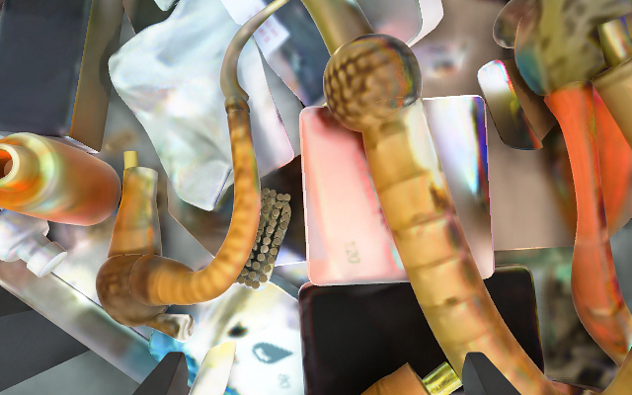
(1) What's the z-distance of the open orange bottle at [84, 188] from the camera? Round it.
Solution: 26 cm
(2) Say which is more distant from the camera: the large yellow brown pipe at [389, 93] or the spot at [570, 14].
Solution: the spot at [570, 14]
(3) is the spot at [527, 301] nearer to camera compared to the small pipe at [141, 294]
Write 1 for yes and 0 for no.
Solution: 0
